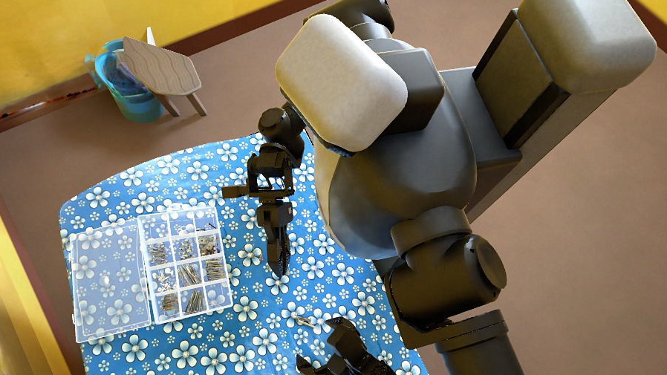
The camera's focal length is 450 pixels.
Where along the depth axis is the clear organizer box at (105, 304), counting from the camera in meters? A rough figure will do. -> 1.0 m
How far does the spot at (73, 186) sit from the clear organizer box at (105, 304) in meters? A rough figure will do. -> 1.1 m
Estimate depth: the spot at (514, 235). (in meters) A rough figure will do. -> 2.1 m
What distance is there between the spot at (126, 347) and the spot at (539, 264) in meters? A rough figure will do. -> 1.8 m
For the spot at (73, 186) and the spot at (284, 291), which is farther from the camera? -> the spot at (73, 186)
